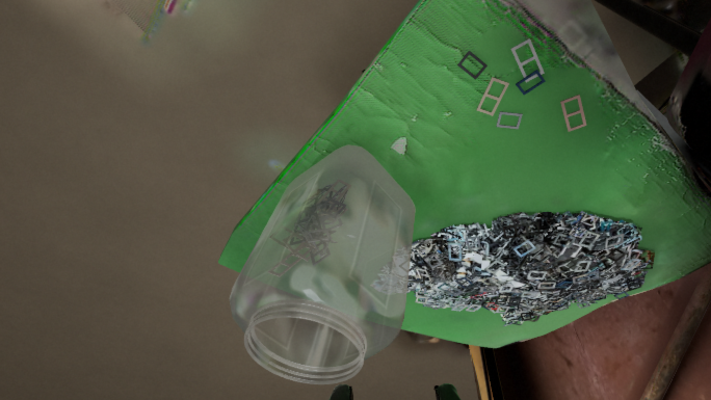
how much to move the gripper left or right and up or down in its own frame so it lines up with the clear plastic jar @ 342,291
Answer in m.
Shift 0.035 m to the left and 0.043 m down.
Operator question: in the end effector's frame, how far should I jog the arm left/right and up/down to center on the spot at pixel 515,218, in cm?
The in-plane displacement from the gripper axis to the spot at pixel 515,218 amounts to 11.9 cm to the right and 6.2 cm down.
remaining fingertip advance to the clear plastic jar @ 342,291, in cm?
About 12.3 cm.
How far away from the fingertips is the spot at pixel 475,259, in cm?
The spot at pixel 475,259 is 33.5 cm away.
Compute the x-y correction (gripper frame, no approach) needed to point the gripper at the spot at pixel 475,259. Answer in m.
The alignment correction needed for the spot at pixel 475,259 in the gripper's own frame is 0.087 m to the right and 0.121 m down.
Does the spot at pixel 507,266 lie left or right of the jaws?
Right!
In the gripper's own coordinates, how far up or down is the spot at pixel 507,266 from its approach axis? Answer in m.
The up/down move of the end effector in its own frame that lines it up with the spot at pixel 507,266 is 0.126 m down.
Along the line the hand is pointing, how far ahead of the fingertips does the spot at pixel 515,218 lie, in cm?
28.1 cm.
